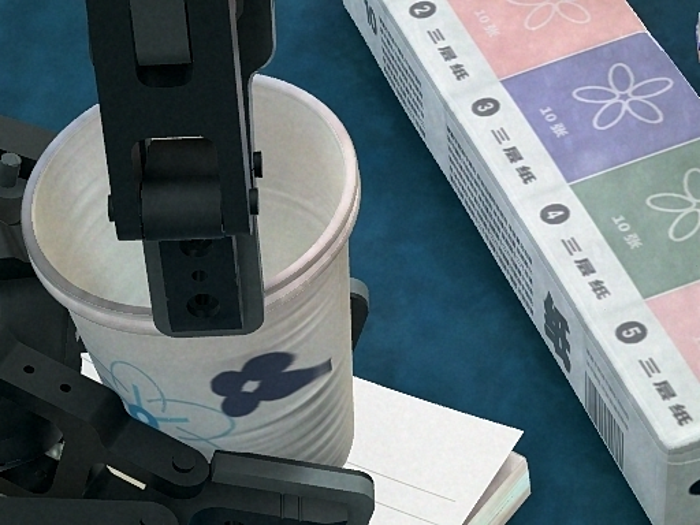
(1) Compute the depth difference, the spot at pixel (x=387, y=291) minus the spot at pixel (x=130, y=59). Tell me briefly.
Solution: 0.360 metres farther.
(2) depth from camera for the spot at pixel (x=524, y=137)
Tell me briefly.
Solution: I'd estimate 0.785 metres.
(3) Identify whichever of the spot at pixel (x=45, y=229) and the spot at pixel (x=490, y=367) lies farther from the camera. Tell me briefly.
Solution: I'd go with the spot at pixel (x=490, y=367).
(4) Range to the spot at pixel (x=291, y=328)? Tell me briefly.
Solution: 0.546 metres, roughly.
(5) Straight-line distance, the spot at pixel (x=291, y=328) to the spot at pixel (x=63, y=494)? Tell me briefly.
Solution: I get 0.069 metres.
